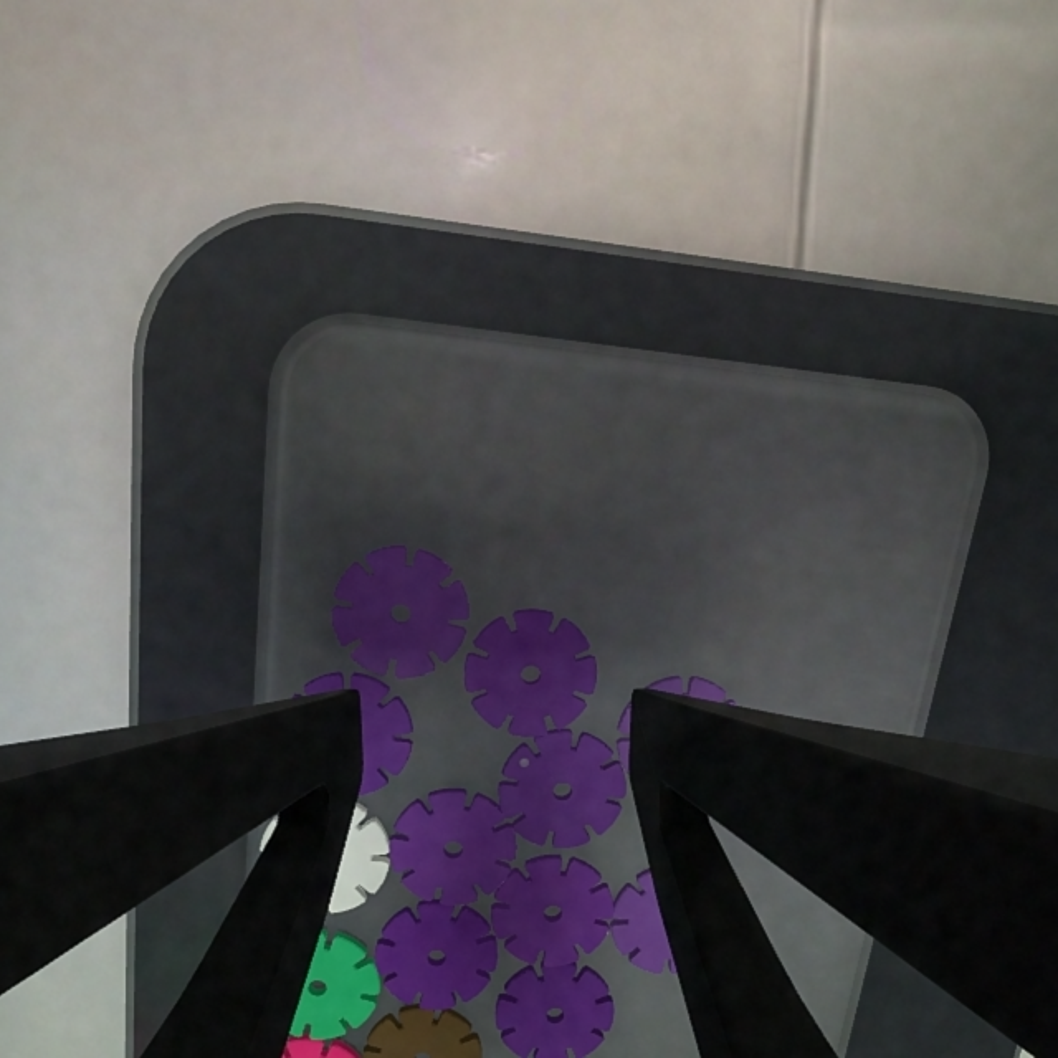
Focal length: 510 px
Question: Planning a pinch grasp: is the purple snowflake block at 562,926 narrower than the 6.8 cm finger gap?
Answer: Yes.

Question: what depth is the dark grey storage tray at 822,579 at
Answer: 13 cm.

